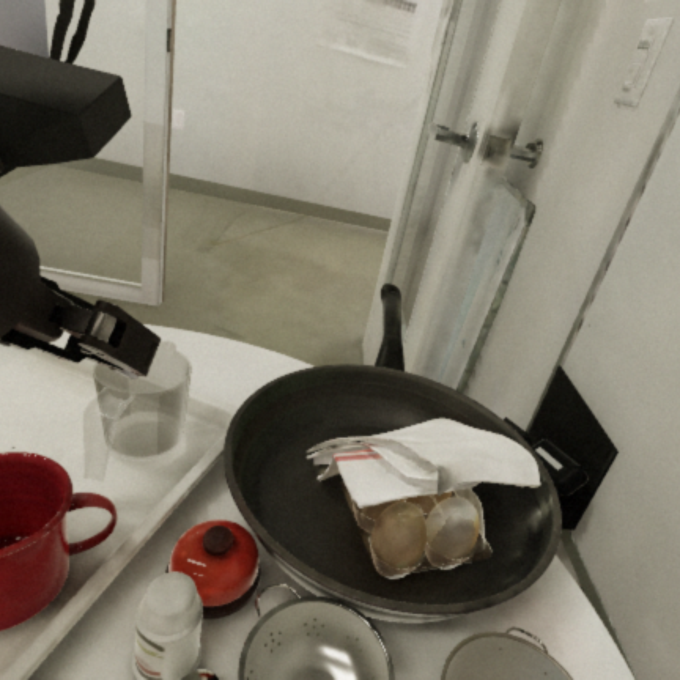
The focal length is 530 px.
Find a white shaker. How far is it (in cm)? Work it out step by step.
Location: (181, 628)
Opposite edges: (135, 624), (201, 627)
Span in pixels = √((201 − 135)² + (627 − 624)²) = 66 px
True span ≈ 3.9 cm
Depth = focal length × true span ÷ span in pixels = 530 × 3.9 ÷ 66 = 31.3 cm
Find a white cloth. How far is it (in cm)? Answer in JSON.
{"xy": [438, 466], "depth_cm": 39.2}
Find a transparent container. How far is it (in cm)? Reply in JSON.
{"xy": [117, 406], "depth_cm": 43.8}
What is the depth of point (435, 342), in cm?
123.3
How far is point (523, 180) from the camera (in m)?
1.189
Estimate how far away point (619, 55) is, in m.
0.868
